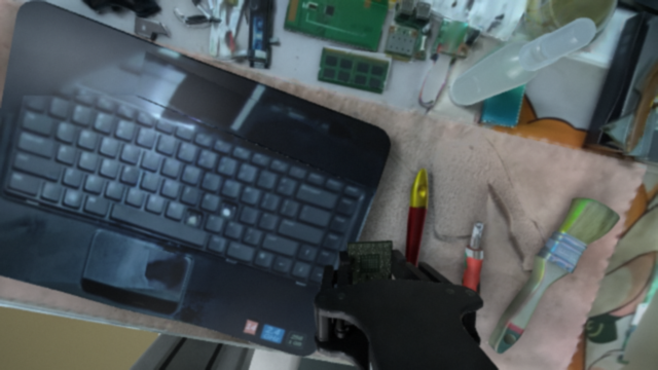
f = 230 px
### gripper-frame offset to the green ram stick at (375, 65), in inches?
0.6 right / 7.0 up / 2.3 forward

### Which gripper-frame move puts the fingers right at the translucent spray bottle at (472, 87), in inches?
3.9 right / 5.9 up / 1.2 forward

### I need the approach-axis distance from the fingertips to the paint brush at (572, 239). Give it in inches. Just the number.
1.7

